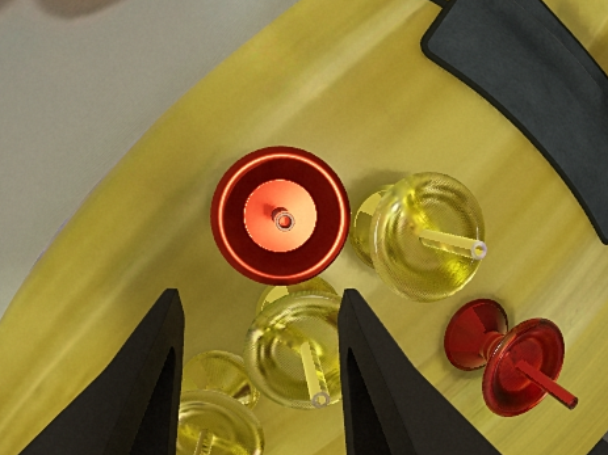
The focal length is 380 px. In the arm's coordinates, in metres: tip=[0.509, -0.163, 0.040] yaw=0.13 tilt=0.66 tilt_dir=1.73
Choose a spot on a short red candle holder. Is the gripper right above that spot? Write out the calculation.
Short red candle holder: pixel (473, 337)
Going straight down, the gripper lands at: (265, 252)
Gap right in the picture ≈ 0.163 m
Gap up in the picture ≈ -0.074 m
Picture right, in the arm's axes = (cos(yaw), sin(yaw)) = (cos(0.13), sin(0.13)) = (0.992, 0.130)
Picture up, in the arm's axes = (-sin(yaw), cos(yaw)) = (-0.130, 0.992)
Move = gap right × picture right + gap up × picture up = 0.163 × (0.992, 0.130) + (-0.074) × (-0.130, 0.992) = (0.171, -0.052) m
Goal = tip + move = (0.509, -0.163) + (0.171, -0.052) = (0.680, -0.215) m
Length of the move = √(0.171² + (-0.052)²) = 0.179 m
Lined up (within 0.02 m)? 0.179 ≥ 0.02, so no
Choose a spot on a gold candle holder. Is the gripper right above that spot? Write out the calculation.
Gold candle holder: pixel (389, 224)
Going straight down, the gripper lands at: (265, 252)
Gap right in the picture ≈ 0.068 m
Gap up in the picture ≈ 0.015 m
Picture right, in the arm's axes = (cos(yaw), sin(yaw)) = (cos(0.13), sin(0.13)) = (0.992, 0.130)
Picture up, in the arm's axes = (-sin(yaw), cos(yaw)) = (-0.130, 0.992)
Move = gap right × picture right + gap up × picture up = 0.068 × (0.992, 0.130) + 0.015 × (-0.130, 0.992) = (0.066, 0.024) m
Goal = tip + move = (0.509, -0.163) + (0.066, 0.024) = (0.575, -0.139) m
Length of the move = √(0.066² + 0.024²) = 0.070 m
Lined up (within 0.02 m)? 0.070 ≥ 0.02, so no
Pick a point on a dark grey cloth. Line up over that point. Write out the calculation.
Dark grey cloth: pixel (504, 15)
Going straight down, the gripper lands at: (265, 252)
Gap right in the picture ≈ 0.202 m
Gap up in the picture ≈ 0.194 m
Picture right, in the arm's axes = (cos(yaw), sin(yaw)) = (cos(0.13), sin(0.13)) = (0.992, 0.130)
Picture up, in the arm's axes = (-sin(yaw), cos(yaw)) = (-0.130, 0.992)
Move = gap right × picture right + gap up × picture up = 0.202 × (0.992, 0.130) + 0.194 × (-0.130, 0.992) = (0.175, 0.219) m
Goal = tip + move = (0.509, -0.163) + (0.175, 0.219) = (0.684, 0.056) m
Length of the move = √(0.175² + 0.219²) = 0.280 m
Lined up already (within 0.02 m)? 0.280 ≥ 0.02, so no
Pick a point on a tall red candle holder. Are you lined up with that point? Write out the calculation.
Tall red candle holder: pixel (304, 211)
Going straight down, the gripper lands at: (265, 252)
Gap right in the picture ≈ 0.021 m
Gap up in the picture ≈ 0.021 m
Picture right, in the arm's axes = (cos(yaw), sin(yaw)) = (cos(0.13), sin(0.13)) = (0.992, 0.130)
Picture up, in the arm's axes = (-sin(yaw), cos(yaw)) = (-0.130, 0.992)
Move = gap right × picture right + gap up × picture up = 0.021 × (0.992, 0.130) + 0.021 × (-0.130, 0.992) = (0.018, 0.024) m
Goal = tip + move = (0.509, -0.163) + (0.018, 0.024) = (0.527, -0.139) m
Length of the move = √(0.018² + 0.024²) = 0.030 m
Lined up (within 0.02 m)? 0.030 ≥ 0.02, so no
